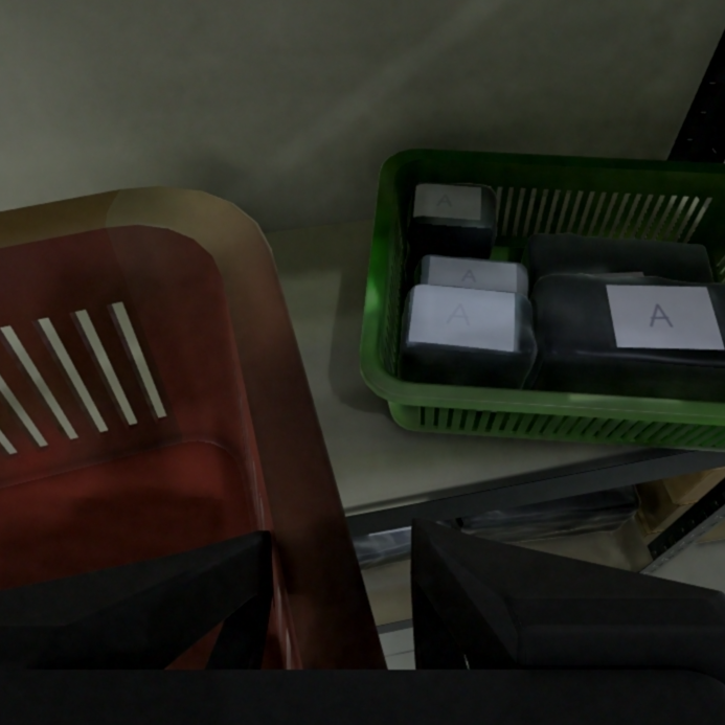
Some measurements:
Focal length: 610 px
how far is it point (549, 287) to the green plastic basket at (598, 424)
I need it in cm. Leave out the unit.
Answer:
10.9
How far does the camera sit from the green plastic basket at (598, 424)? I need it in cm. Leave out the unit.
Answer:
43.4
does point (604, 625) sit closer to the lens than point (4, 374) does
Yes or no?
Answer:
yes
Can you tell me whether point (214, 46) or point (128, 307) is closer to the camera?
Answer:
point (128, 307)
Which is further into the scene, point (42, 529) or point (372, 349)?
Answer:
point (372, 349)
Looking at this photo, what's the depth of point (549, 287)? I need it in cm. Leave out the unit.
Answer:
46.0
